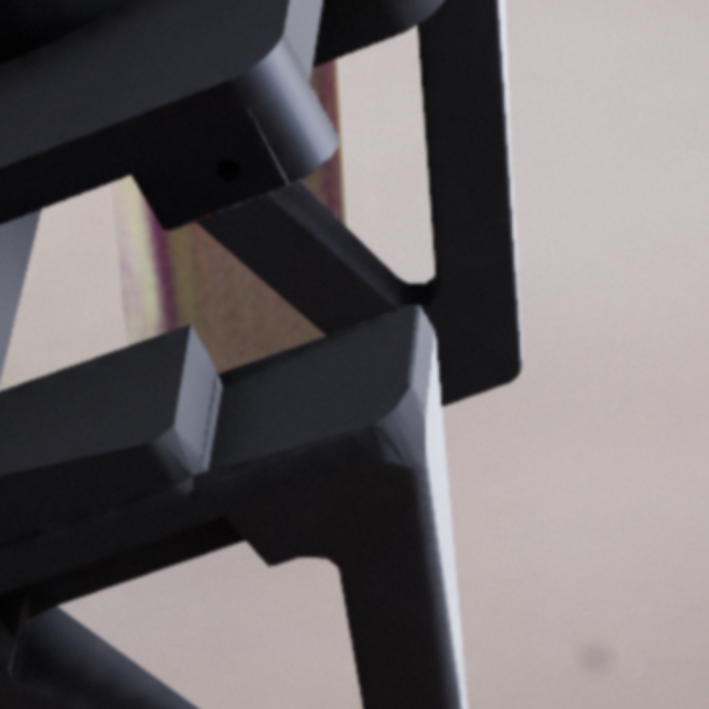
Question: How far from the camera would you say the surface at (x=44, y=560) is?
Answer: The surface at (x=44, y=560) sits about 46.2 cm away.

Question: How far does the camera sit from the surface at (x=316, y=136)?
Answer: Depth: 46.2 cm.

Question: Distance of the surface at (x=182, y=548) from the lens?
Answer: It's 47.2 cm away.

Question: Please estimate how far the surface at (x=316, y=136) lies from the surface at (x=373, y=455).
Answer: That's roughly 3.3 cm.

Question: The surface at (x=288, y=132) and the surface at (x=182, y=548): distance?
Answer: Roughly 4.4 cm in a straight line.

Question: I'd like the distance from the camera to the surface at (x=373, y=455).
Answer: Roughly 45.3 cm from the viewpoint.

